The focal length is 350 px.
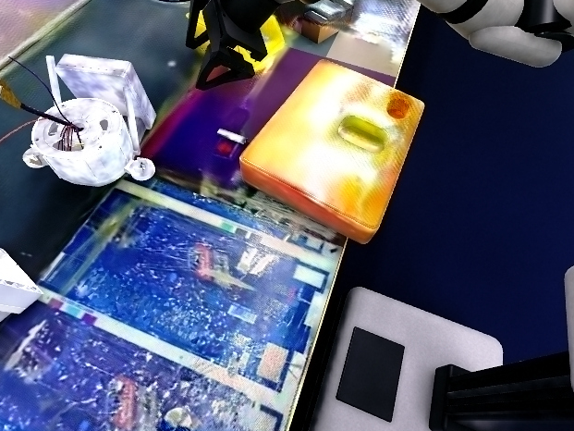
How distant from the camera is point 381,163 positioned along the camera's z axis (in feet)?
1.764

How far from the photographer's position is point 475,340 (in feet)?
3.377

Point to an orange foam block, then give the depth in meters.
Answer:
[348, 130], 0.599 meters

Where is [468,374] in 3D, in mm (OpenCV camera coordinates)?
(413, 361, 808)

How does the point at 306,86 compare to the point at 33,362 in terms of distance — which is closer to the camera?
the point at 33,362

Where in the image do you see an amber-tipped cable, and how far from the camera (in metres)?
(7,95), 0.383 metres

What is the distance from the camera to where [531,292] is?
1.323 metres

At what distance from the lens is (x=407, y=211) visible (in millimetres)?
1463

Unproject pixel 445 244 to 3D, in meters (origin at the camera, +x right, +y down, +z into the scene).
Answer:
(0.633, 0.115, 1.397)

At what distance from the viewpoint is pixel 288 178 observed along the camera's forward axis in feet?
1.654

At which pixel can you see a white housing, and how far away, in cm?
(103, 111), 50.5 cm

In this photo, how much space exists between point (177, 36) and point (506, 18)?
64.3 cm

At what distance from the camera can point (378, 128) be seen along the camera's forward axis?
57.7cm

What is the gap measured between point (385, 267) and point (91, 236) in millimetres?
1067

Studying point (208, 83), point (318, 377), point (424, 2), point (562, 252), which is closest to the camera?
point (424, 2)

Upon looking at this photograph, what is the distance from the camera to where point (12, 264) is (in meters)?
0.471

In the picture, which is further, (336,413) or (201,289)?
(336,413)

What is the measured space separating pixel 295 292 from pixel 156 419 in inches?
8.84

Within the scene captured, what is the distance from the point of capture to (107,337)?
44.1cm

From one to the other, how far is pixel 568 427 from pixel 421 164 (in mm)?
1197
